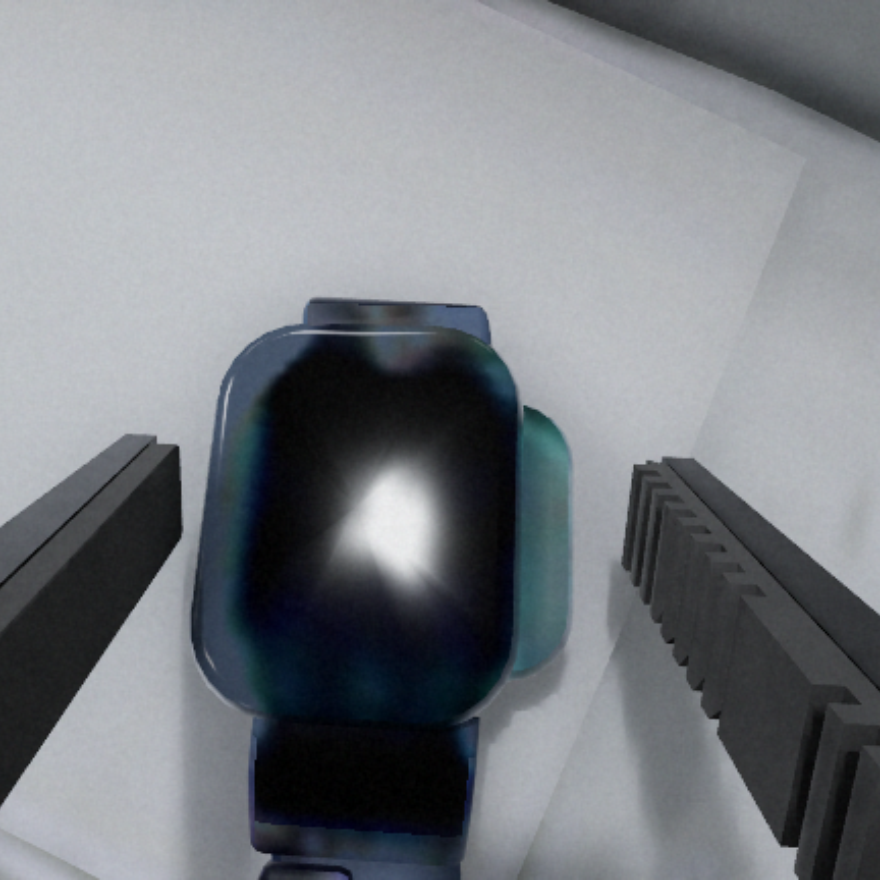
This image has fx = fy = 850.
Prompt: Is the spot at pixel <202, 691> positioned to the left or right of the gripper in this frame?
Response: left

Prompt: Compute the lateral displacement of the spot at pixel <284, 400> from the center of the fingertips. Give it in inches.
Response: left: 0.6

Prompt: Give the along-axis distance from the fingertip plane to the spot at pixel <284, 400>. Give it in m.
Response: 0.007

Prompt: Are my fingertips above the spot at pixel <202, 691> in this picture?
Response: yes

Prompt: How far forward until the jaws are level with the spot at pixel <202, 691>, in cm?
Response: 0.7

